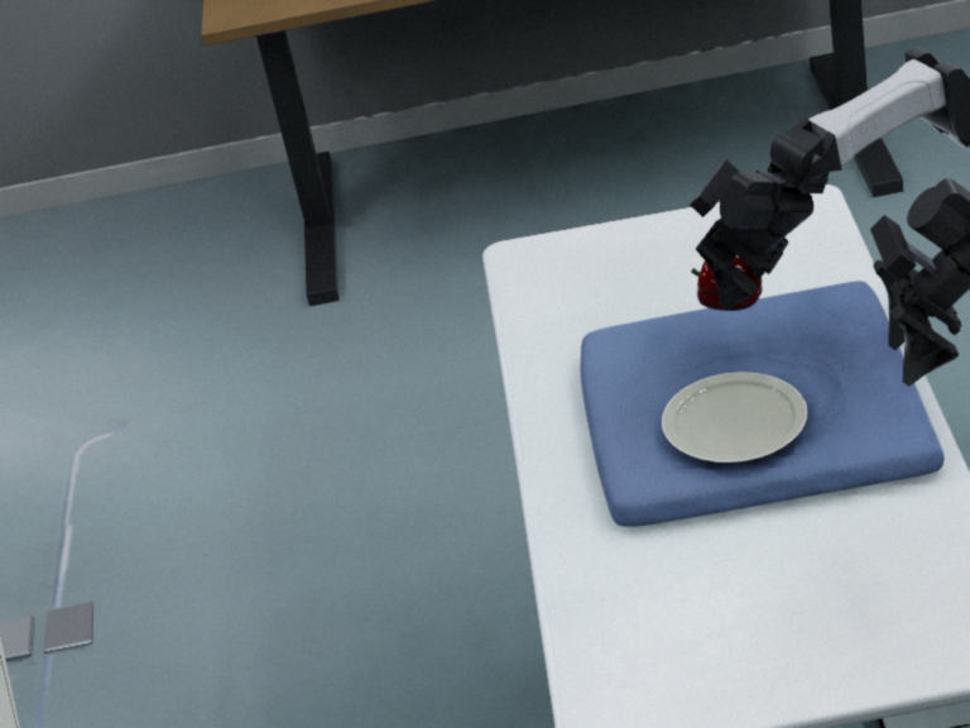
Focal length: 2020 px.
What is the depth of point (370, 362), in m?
4.376
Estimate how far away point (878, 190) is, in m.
4.552
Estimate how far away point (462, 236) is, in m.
4.728
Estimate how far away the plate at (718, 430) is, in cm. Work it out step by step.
True size ≈ 19.5 cm
Opposite edges: (661, 417), (807, 417)
Size in pixels = 807 - 661 = 146 px
Depth = focal length * true size / size in pixels = 2020 * 19.5 / 146 = 269.8 cm
